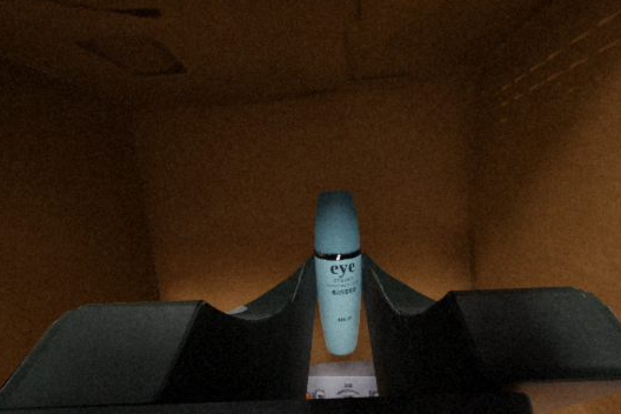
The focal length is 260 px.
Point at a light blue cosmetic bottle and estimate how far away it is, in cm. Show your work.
Pixel: (344, 341)
Opposite edges: (317, 301), (361, 301)
Span in the image = 361 - 317 = 44 px
Actual span ≈ 2.3 cm
Depth = focal length · actual span / span in the image = 260 · 2.3 / 44 = 13.6 cm
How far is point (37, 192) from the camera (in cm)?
10.8
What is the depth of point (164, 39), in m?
0.096
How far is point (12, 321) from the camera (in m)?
0.098
